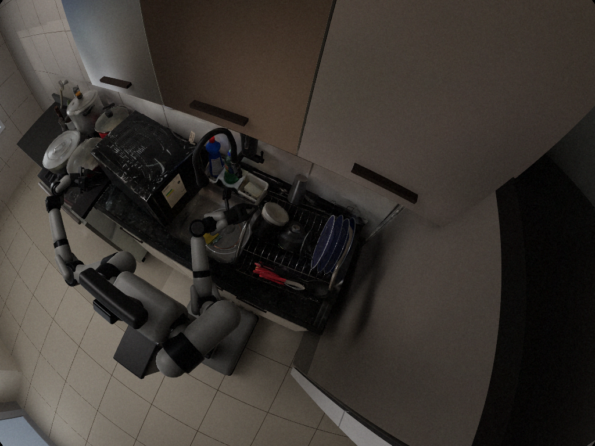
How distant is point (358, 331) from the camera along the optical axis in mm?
801

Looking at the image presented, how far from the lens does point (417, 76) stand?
0.290 meters

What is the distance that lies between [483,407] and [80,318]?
249.9 centimetres

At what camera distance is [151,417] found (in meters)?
1.300

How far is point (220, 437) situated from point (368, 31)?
7.287 feet

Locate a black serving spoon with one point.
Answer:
(318, 285)

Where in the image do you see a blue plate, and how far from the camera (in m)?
(319,255), 1.053 m

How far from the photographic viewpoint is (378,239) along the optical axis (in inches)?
39.00

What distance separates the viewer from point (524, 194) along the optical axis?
319 mm

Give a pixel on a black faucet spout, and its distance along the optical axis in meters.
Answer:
(203,179), 0.846 meters

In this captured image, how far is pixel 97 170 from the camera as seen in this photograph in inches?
39.82

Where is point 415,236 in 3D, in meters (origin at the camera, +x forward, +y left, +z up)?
(0.674, -0.336, -0.037)

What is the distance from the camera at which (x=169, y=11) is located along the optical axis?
1.036ft

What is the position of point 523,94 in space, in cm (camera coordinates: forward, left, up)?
(21.9, -31.0, 17.6)

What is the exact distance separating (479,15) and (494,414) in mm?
493

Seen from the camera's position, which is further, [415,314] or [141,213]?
[141,213]

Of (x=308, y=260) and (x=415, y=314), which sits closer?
(x=415, y=314)

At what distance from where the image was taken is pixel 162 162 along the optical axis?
2.909 feet

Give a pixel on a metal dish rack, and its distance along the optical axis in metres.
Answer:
(258, 202), 1.005 metres

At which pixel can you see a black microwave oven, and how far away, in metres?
[163,190], 0.883 metres

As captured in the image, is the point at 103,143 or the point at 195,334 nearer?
the point at 195,334

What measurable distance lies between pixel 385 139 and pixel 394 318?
450 millimetres
